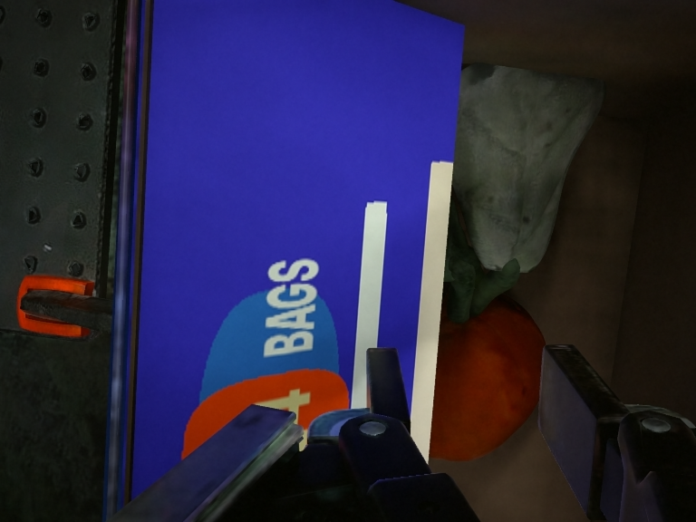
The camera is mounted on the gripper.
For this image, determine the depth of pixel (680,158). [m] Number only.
0.292
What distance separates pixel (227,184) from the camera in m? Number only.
0.158
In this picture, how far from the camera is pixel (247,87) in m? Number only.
0.158
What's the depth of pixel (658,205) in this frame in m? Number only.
0.315
